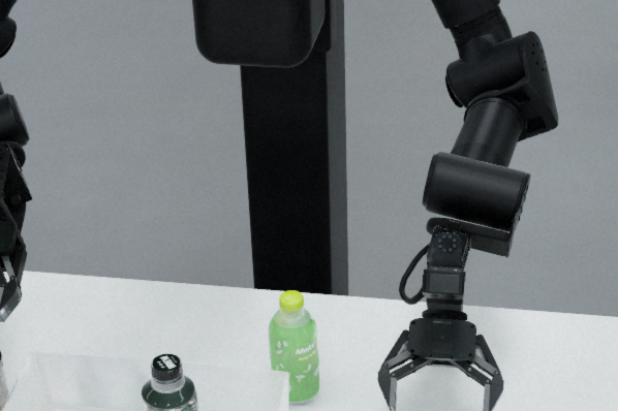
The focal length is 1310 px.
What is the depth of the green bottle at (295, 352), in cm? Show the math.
Actual size ≈ 6.1 cm
Edges: (269, 355), (318, 351)
Size in the image = sqrt((318 - 269)^2 + (355 - 351)^2) = 49 px
Distance from the camera = focal length * actual size / size in the image = 1310 * 6.1 / 49 = 163.1 cm
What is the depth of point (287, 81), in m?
2.204
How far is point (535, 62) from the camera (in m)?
1.773
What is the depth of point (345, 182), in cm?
246.0
